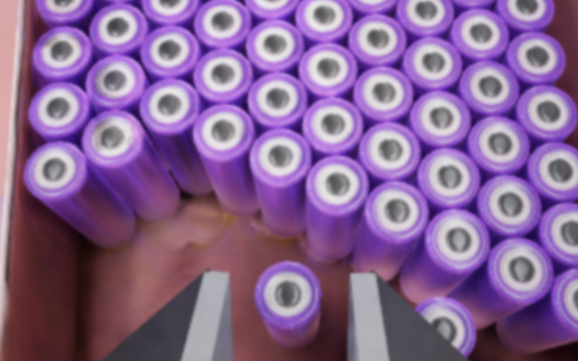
Question: Check: the purple battery at column 294, row 308 nearer than 10 centimetres to camera?
Answer: No.

Question: Please identify which of pixel column 460, row 32 and pixel column 168, row 209 is nearest the camera.
Answer: Looks like pixel column 460, row 32.

Question: Pixel column 65, row 289 and pixel column 489, row 90: which one is nearer to the camera?
Answer: Closer: pixel column 489, row 90

Question: Farther one, pixel column 126, row 277 or pixel column 415, row 226?
Answer: The farther one is pixel column 126, row 277.

